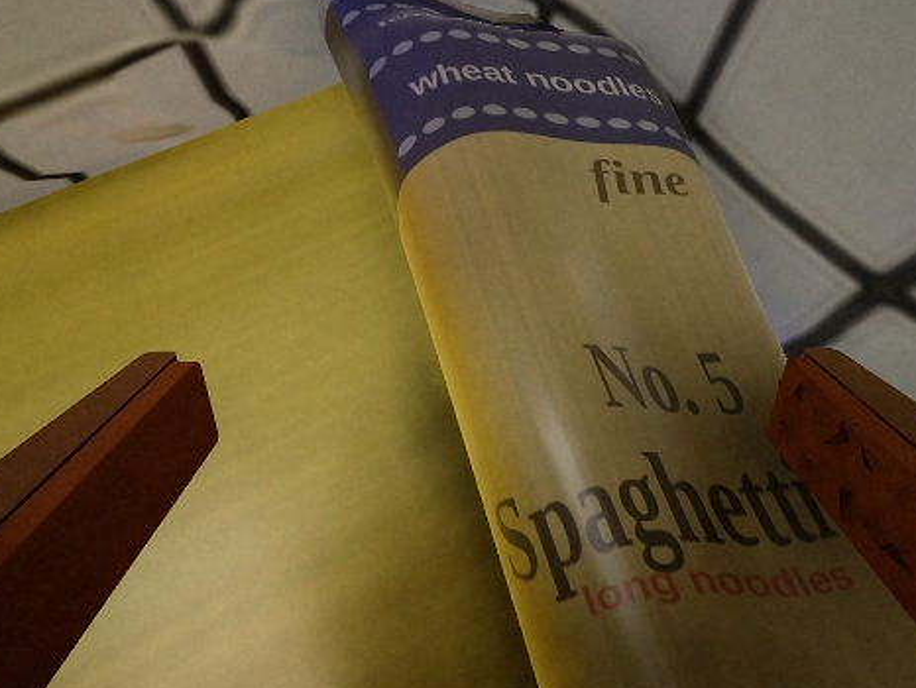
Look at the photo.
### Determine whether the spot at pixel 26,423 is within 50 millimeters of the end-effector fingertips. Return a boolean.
false

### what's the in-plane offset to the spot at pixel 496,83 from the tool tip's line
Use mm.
right by 2 millimeters, then up by 36 millimeters

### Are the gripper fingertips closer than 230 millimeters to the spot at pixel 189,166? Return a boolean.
true

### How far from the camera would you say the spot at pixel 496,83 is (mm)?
107 millimeters

